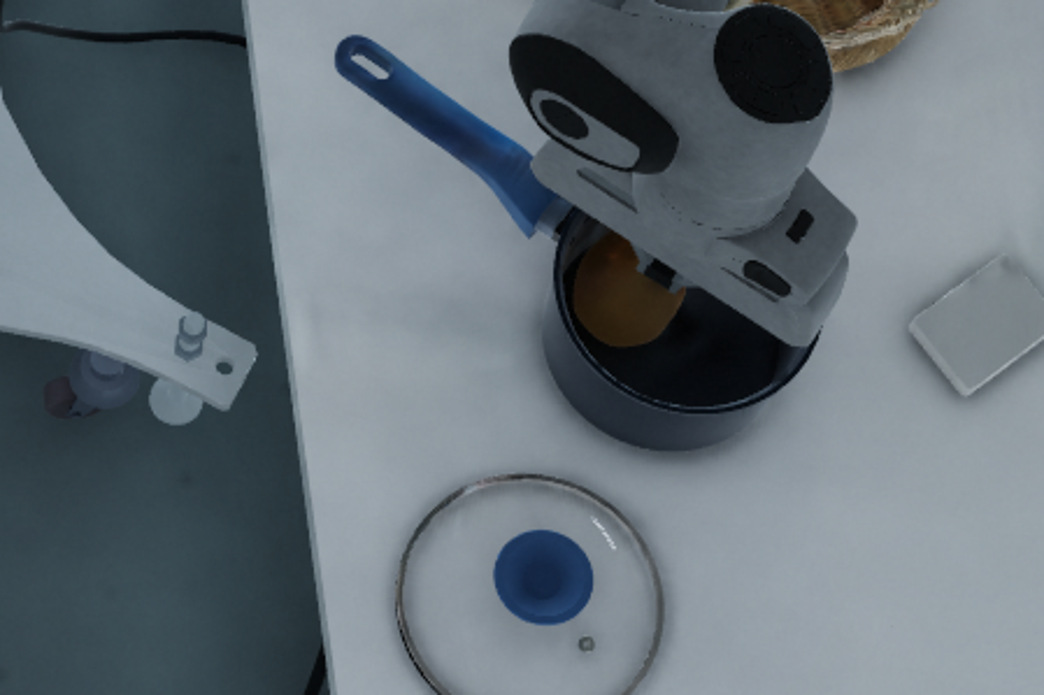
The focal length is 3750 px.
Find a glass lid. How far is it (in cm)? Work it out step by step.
Position in the image: (542, 640)
Endpoints: (395, 604), (664, 604)
Span in the image = 664 - 395 = 269 px
Actual span: about 16.7 cm
Distance = focal length * actual span / span in the image = 3750 * 16.7 / 269 = 232.8 cm
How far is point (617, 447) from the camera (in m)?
2.357
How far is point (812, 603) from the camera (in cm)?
234.3
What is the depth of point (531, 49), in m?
2.080
